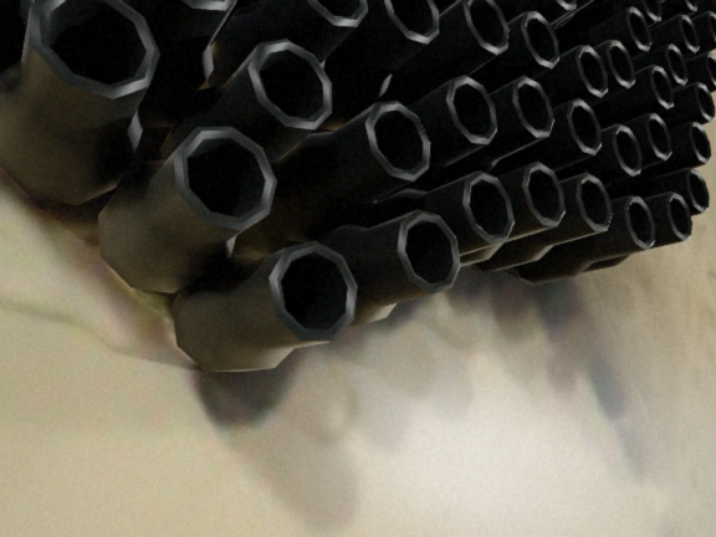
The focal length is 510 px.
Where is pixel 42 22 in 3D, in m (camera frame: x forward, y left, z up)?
(0.070, 0.044, 0.034)

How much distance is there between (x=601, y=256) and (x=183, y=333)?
0.136 meters

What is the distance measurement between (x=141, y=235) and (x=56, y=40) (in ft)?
0.112

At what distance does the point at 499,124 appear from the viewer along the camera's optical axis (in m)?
0.143

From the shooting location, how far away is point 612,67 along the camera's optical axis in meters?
0.177

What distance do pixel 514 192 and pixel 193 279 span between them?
0.083 m

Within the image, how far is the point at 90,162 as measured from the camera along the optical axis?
9.0 centimetres

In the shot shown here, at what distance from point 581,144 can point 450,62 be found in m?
0.047

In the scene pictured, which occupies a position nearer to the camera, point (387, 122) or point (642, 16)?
point (387, 122)

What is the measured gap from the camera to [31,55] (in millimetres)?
70

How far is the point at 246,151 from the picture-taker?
86 mm

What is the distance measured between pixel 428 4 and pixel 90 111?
8.5 cm

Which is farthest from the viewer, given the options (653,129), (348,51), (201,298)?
(653,129)

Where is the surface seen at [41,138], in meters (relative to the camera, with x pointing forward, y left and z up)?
(0.084, 0.054, 0.022)

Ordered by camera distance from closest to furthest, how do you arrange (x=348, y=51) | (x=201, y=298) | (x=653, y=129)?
(x=201, y=298), (x=348, y=51), (x=653, y=129)

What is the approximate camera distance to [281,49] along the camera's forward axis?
95 mm

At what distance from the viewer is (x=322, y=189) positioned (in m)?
0.118

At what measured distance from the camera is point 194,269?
0.322ft

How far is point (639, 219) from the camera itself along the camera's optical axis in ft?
0.569

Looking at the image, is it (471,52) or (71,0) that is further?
(471,52)

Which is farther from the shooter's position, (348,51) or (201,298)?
(348,51)

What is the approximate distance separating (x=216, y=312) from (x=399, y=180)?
0.046 metres

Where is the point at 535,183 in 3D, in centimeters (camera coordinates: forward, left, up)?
(14.5, -4.9, 2.4)
